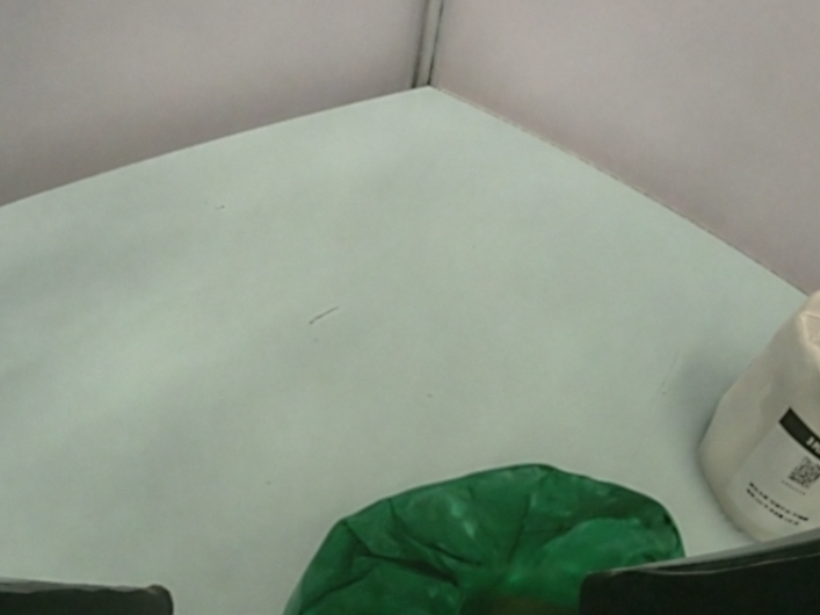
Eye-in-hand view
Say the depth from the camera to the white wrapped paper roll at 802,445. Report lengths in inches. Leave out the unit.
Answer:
8
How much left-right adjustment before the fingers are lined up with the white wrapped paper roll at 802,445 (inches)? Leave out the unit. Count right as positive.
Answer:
+9
